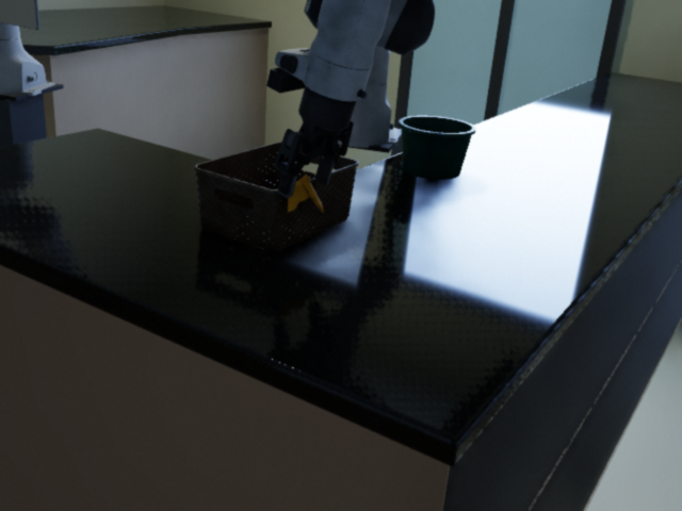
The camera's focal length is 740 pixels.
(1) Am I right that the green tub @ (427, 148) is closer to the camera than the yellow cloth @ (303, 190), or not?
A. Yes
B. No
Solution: B
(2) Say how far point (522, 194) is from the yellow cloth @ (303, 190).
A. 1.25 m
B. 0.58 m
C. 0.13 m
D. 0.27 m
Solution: B
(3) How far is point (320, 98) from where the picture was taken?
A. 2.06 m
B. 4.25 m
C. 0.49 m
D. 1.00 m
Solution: D
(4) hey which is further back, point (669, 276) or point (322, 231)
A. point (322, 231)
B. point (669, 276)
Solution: B
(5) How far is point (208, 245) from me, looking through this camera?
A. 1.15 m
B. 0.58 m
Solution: A
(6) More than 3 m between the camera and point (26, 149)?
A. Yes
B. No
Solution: B
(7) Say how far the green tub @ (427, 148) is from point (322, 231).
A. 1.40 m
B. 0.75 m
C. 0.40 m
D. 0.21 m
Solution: C
